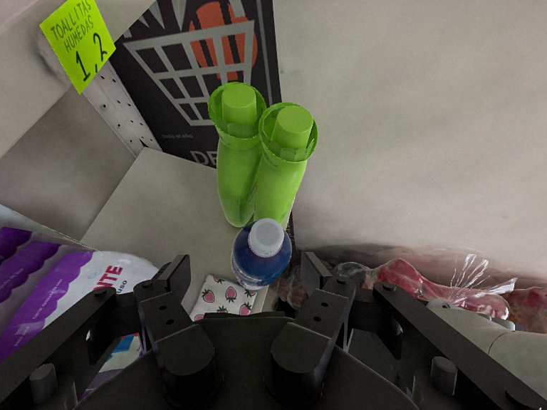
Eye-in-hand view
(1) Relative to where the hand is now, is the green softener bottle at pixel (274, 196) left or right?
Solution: right
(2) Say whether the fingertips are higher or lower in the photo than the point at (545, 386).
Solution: Higher.
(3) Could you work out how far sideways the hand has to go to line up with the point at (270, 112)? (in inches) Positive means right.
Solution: 1.0
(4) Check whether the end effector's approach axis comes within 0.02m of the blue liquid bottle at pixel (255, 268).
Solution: Nope.
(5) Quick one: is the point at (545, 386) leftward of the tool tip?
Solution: Nope.
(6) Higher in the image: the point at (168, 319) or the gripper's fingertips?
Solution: The gripper's fingertips.
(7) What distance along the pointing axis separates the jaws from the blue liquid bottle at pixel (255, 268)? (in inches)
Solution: 2.5
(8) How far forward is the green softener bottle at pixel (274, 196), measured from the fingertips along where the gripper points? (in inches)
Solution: 5.1
